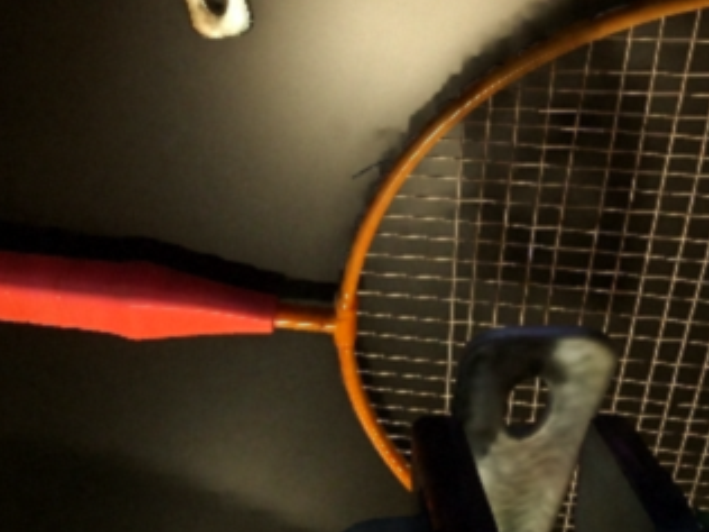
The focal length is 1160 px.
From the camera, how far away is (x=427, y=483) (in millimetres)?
147

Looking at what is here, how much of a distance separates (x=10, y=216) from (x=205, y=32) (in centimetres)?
11.9

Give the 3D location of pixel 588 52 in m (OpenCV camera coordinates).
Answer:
(0.069, -0.063, 0.344)

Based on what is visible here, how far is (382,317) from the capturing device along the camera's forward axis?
1.431 feet

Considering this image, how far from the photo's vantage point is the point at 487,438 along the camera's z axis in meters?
0.167

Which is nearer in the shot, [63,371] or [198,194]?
[198,194]

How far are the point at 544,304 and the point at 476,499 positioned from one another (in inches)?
11.25

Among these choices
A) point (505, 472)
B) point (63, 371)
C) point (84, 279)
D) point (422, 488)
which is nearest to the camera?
point (422, 488)

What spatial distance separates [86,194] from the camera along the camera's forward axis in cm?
41.8

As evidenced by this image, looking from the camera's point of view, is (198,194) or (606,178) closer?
(606,178)

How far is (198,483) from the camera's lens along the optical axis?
1.699ft

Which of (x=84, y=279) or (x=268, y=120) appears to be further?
(x=84, y=279)

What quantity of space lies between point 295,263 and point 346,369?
0.045 metres

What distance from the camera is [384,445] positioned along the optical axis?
0.464 m

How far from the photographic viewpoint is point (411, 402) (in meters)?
0.464

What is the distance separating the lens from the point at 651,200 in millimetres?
384

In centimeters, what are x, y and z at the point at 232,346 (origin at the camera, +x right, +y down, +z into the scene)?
(-4.8, 3.2, 45.8)

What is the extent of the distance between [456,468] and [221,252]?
0.287 m

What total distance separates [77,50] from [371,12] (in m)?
0.100

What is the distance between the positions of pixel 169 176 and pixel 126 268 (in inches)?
1.63

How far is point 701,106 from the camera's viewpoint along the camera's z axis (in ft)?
1.178

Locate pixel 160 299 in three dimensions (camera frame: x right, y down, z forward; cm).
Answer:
(-7.0, 1.2, 41.9)

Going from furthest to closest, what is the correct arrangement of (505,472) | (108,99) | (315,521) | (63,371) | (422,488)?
(315,521) > (63,371) > (108,99) > (505,472) > (422,488)
